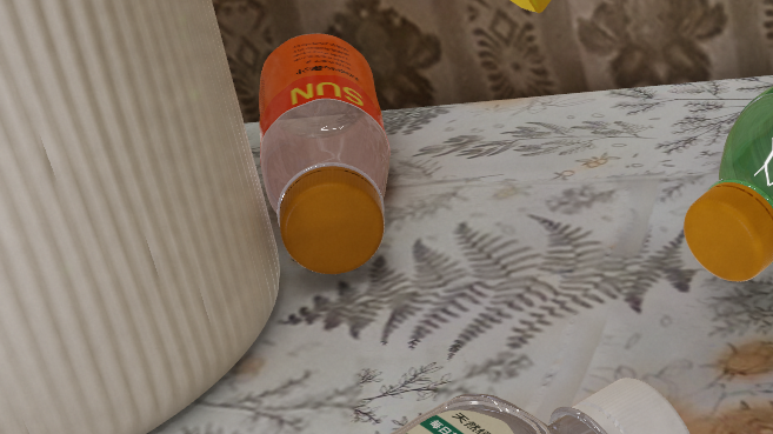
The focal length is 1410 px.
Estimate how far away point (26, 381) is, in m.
0.452
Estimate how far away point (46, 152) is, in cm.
43.2
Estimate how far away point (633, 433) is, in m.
0.353
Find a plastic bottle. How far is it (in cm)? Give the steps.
Position in the image: (319, 79)
Edge pixels: (260, 134), (382, 117)
Size in pixels = √((382 − 260)² + (134 − 117)²) = 123 px
True size ≈ 5.2 cm
Depth = focal length × true size / size in pixels = 1410 × 5.2 / 123 = 59.6 cm
